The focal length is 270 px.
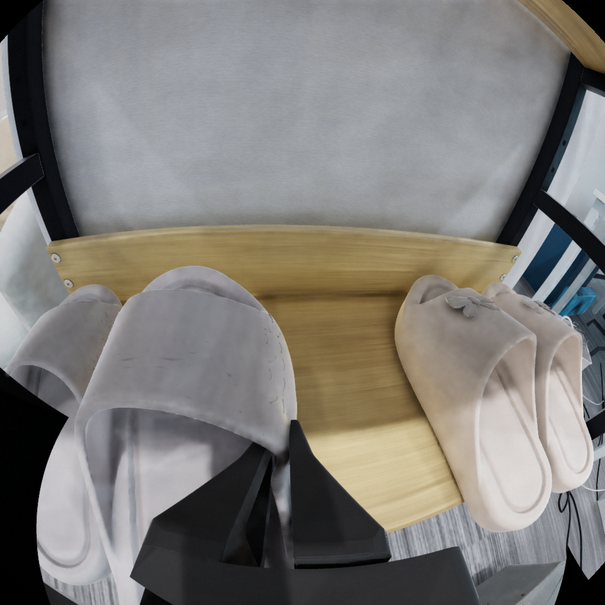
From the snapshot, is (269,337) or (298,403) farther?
(298,403)

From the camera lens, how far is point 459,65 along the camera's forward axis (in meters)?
0.16

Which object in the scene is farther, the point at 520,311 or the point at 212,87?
the point at 520,311

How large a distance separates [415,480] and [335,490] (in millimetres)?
168

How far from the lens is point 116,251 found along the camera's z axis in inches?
8.48

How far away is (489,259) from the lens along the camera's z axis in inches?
11.96

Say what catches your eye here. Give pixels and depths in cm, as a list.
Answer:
- slipper [495,470]: 14.8 cm

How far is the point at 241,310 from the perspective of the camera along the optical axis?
0.13 meters

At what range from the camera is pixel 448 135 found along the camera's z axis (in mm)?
216

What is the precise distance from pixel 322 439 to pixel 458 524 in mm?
689

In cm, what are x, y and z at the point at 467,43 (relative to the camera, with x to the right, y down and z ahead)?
(15.3, -24.2, 14.0)

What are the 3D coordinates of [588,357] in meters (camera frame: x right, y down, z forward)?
(1.294, 0.247, 0.737)

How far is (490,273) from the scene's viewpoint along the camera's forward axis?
326 mm

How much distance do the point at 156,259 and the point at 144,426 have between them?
6.53 inches

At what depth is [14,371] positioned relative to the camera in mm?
123

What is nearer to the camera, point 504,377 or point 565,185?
point 504,377

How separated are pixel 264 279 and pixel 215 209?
3.37 inches

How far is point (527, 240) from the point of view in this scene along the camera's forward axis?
1.123ft
